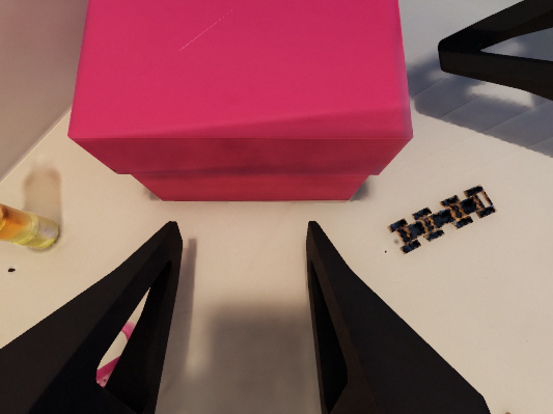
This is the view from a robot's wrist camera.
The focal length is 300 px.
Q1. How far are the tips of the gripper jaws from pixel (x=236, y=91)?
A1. 0.054 m.

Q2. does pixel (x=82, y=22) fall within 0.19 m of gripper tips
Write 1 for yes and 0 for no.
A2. 1

